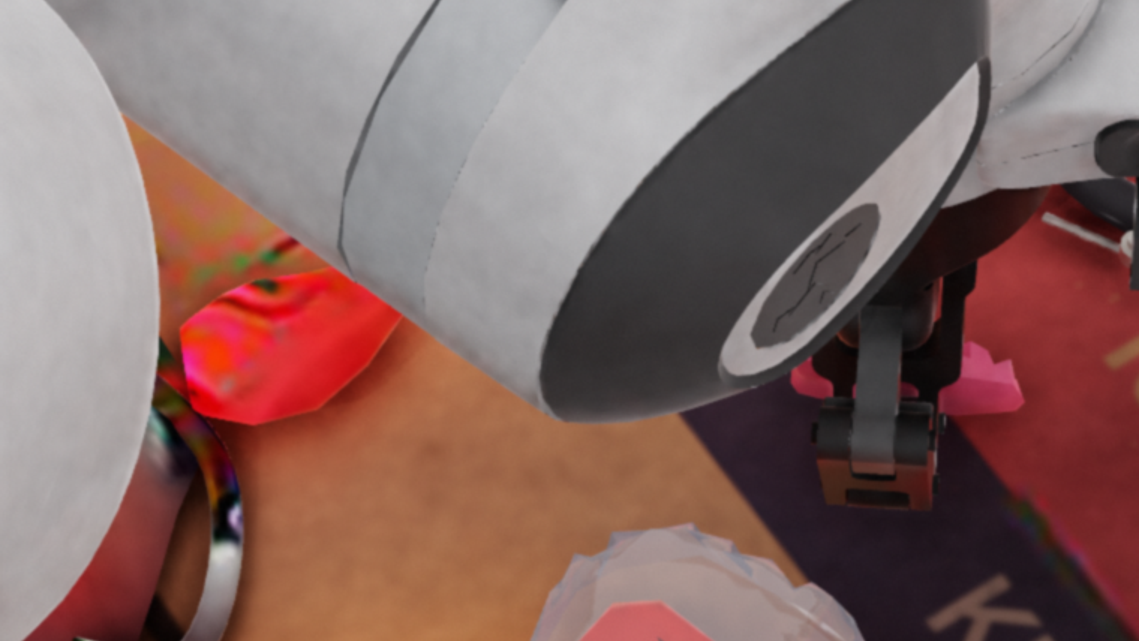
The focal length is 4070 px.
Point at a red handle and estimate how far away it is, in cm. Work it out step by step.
Pixel: (294, 345)
Edges: (277, 277), (309, 411)
Size in the image = √((309 - 277)² + (411 - 277)²) = 138 px
Actual size ≈ 3.5 cm
Depth = focal length × actual size / size in the image = 4070 × 3.5 / 138 = 103.2 cm
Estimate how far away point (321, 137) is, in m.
0.694
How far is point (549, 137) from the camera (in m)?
0.675
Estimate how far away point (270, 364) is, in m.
0.988
